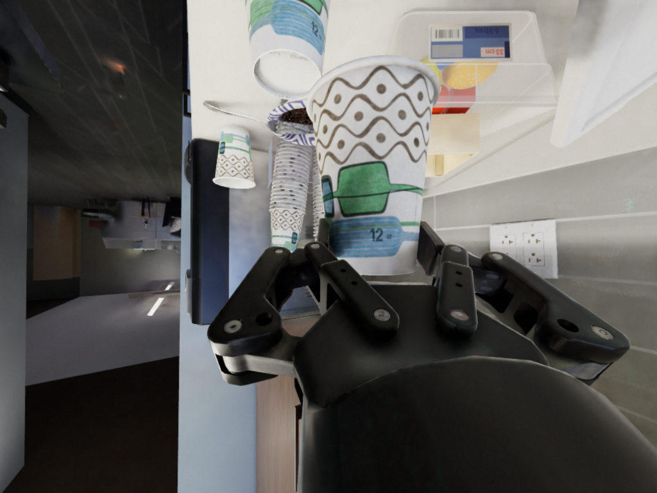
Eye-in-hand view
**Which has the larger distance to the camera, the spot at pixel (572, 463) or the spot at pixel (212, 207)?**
spot at pixel (212, 207)

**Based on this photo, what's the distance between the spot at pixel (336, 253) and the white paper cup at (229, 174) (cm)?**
42

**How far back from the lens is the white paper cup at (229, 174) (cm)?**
48

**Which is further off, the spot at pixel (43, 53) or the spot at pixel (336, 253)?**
spot at pixel (43, 53)

